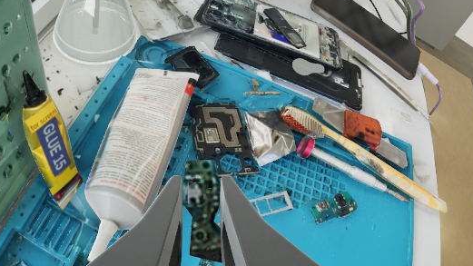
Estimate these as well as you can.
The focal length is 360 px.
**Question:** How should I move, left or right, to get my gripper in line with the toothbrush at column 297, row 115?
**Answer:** right

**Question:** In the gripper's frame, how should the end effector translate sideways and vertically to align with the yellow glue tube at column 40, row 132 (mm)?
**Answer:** 93 left; 29 down

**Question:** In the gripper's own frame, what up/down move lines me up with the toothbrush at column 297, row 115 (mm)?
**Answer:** 73 down

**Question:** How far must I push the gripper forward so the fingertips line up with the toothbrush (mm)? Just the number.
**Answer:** 167

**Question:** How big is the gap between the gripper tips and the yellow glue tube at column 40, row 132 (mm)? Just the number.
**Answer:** 122

